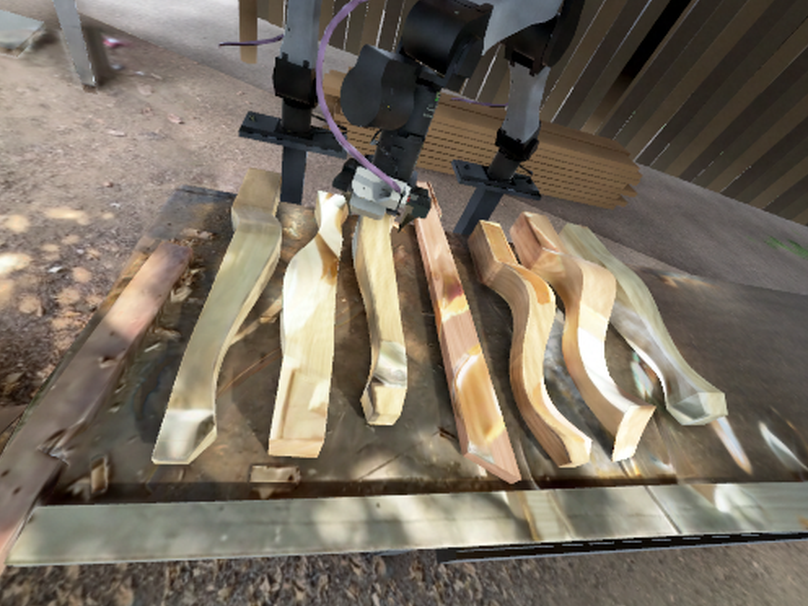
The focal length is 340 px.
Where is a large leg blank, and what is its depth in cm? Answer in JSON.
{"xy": [318, 292], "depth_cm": 39.7}
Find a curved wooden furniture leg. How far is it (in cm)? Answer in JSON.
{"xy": [518, 285], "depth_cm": 52.4}
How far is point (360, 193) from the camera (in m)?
0.378
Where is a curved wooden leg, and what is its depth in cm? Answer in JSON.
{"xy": [385, 391], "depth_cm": 35.8}
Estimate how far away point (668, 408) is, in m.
0.505
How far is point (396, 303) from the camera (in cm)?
45.9
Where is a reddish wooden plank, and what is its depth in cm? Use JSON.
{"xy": [492, 448], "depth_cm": 37.3}
